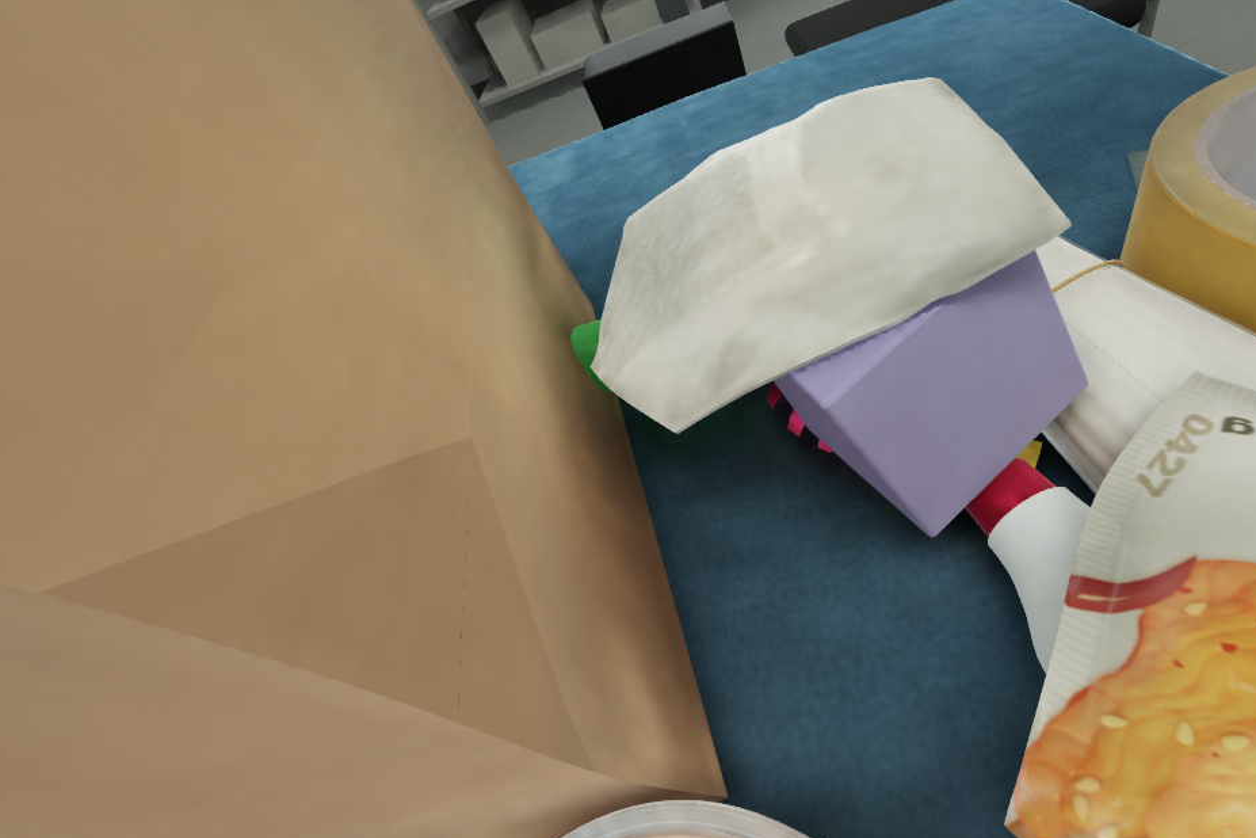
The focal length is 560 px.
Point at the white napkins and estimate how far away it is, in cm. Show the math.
Location: (705, 313)
Edge pixels: (599, 341), (1003, 139)
Apparent span = √((1003 - 599)² + (341 - 139)²) = 452 px
Actual span ≈ 11.4 cm
Depth = focal length × actual span / apparent span = 560 × 11.4 / 452 = 14.1 cm
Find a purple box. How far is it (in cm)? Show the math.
Location: (1000, 391)
Edge pixels: (846, 462), (1075, 347)
Apparent span = √((1075 - 846)² + (462 - 347)²) = 256 px
Actual span ≈ 5.4 cm
Depth = focal length × actual span / apparent span = 560 × 5.4 / 256 = 11.8 cm
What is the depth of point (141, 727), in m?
0.044
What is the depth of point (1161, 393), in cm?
12.3
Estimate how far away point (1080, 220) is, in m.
0.211
